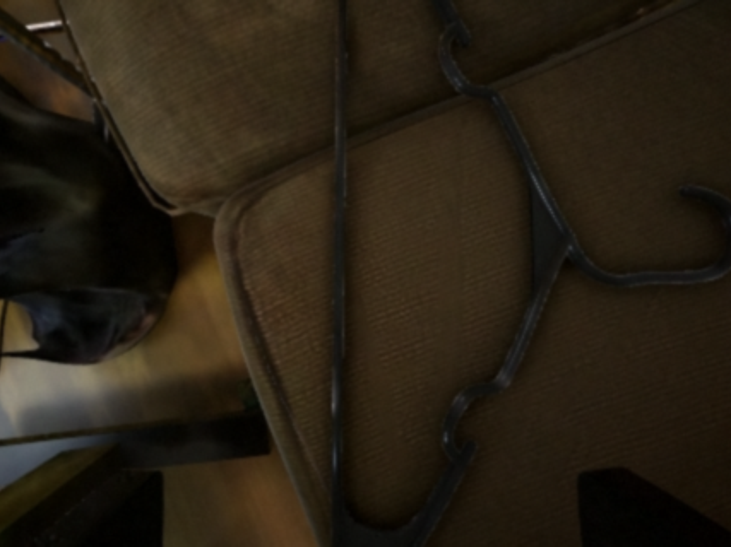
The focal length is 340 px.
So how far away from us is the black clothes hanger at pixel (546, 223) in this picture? Roughly 205 mm
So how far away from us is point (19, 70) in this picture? Roughly 639 mm
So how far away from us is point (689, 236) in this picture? Roughly 220 mm
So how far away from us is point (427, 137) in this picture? Roughly 213 mm
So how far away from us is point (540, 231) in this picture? Roughly 204 mm
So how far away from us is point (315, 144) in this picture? Roughly 224 mm
